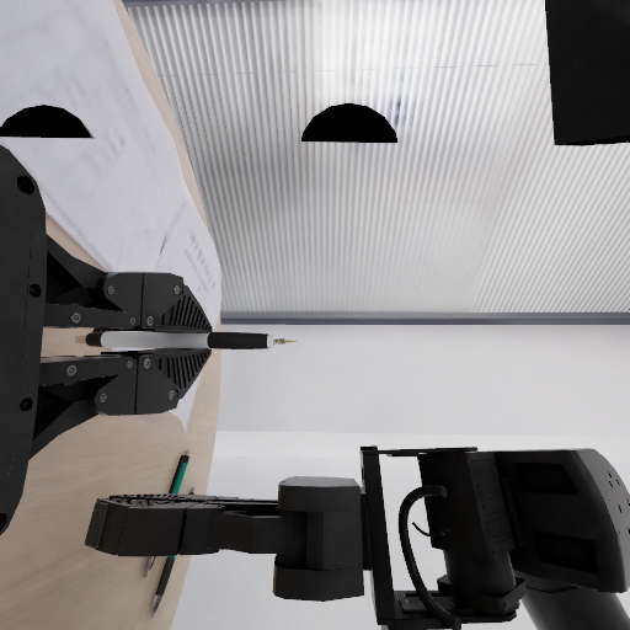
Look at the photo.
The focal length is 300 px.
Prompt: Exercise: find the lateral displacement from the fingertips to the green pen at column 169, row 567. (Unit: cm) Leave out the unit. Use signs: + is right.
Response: -12.2

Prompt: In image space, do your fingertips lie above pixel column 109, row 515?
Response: yes

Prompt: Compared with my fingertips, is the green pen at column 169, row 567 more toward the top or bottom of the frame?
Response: bottom

